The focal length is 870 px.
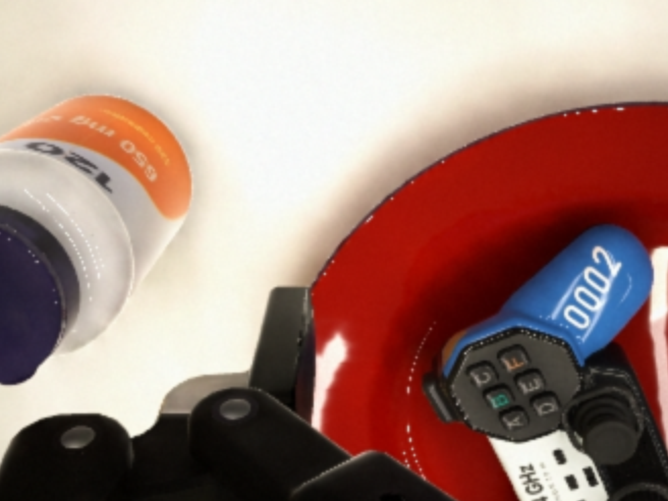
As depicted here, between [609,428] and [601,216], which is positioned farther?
[601,216]

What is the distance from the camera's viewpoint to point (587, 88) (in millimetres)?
302

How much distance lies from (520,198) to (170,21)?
5.38 inches

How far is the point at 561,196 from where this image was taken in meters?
0.302

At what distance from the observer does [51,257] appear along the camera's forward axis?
227 millimetres

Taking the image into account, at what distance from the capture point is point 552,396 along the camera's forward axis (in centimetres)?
29.8

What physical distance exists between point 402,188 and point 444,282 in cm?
4.8

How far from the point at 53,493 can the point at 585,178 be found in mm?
239

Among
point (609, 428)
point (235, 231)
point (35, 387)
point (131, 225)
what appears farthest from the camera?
point (35, 387)

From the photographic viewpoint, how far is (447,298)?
13.09 inches

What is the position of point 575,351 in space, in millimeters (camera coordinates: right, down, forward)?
(83, 35, 295)

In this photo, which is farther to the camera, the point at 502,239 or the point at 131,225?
the point at 502,239

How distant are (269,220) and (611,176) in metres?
0.125

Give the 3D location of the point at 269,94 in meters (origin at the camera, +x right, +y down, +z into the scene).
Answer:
(-0.023, -0.056, 0.312)

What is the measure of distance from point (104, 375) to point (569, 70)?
0.219 m

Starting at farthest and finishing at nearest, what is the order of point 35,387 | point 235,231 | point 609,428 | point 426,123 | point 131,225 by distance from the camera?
point 35,387 → point 235,231 → point 426,123 → point 609,428 → point 131,225

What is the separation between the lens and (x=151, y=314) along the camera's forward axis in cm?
34.9

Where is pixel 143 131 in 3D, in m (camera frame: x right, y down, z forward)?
(-0.064, -0.040, 0.297)

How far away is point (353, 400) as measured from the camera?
13.36 inches

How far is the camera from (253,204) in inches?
12.93

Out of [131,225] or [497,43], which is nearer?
[131,225]

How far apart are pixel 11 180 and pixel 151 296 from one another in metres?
0.116

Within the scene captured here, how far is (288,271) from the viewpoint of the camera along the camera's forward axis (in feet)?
1.107
